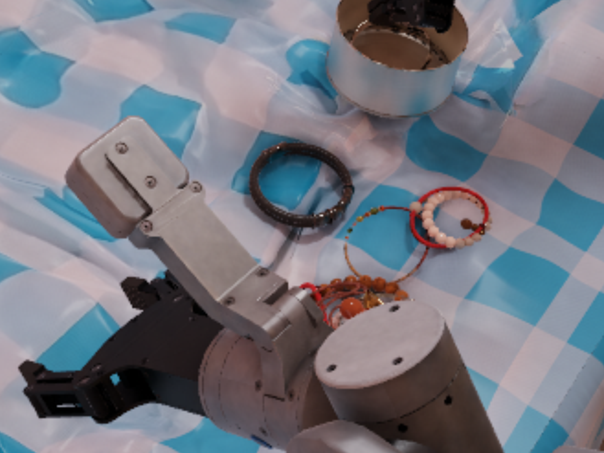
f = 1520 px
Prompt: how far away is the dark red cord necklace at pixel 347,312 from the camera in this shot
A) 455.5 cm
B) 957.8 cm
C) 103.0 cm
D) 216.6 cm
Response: C

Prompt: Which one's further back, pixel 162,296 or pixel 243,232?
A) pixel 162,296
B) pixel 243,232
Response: B

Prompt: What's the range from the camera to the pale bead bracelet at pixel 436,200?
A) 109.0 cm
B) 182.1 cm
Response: A

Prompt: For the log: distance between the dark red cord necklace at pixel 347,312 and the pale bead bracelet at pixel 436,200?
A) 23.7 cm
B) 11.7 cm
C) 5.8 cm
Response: B

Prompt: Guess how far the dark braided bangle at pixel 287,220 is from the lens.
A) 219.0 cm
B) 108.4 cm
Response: B

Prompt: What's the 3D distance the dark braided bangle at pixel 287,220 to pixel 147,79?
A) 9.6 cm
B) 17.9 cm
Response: B

